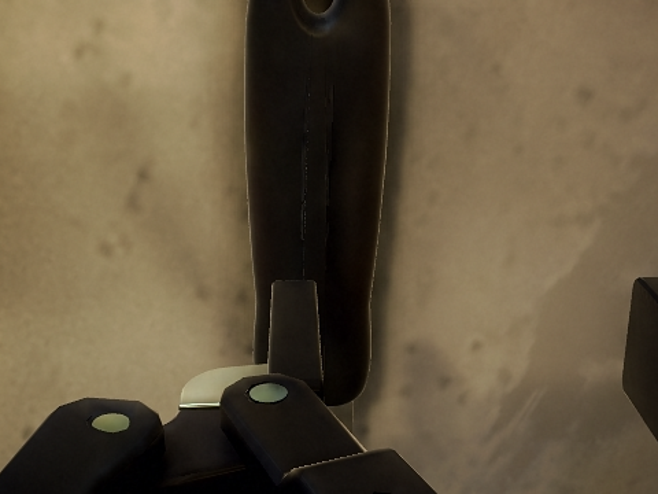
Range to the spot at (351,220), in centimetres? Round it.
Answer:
22
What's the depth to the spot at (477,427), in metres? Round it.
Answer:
0.25
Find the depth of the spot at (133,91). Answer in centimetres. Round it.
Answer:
22
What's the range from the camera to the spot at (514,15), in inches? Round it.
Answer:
9
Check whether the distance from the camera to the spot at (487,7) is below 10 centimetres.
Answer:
Nope
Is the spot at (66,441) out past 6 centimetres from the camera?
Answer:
Yep
